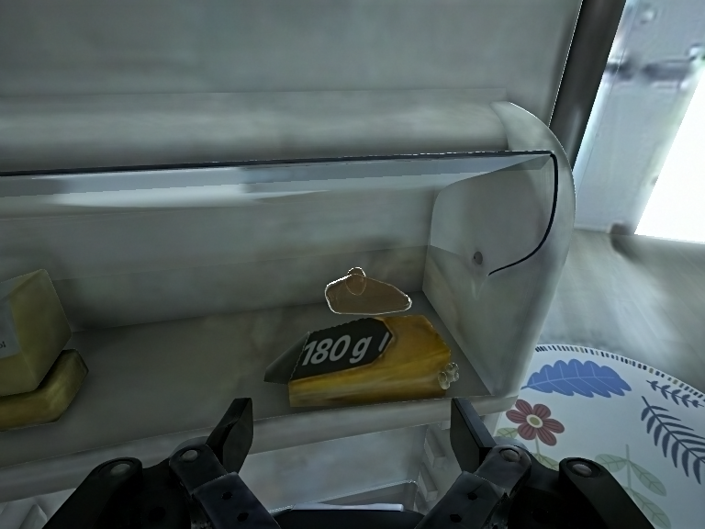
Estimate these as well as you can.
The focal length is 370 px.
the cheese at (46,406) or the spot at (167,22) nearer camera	the spot at (167,22)
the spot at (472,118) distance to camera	184 mm
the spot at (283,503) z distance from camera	433 mm
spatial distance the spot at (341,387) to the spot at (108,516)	120 mm
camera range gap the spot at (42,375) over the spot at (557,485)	85 mm
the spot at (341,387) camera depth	200 mm
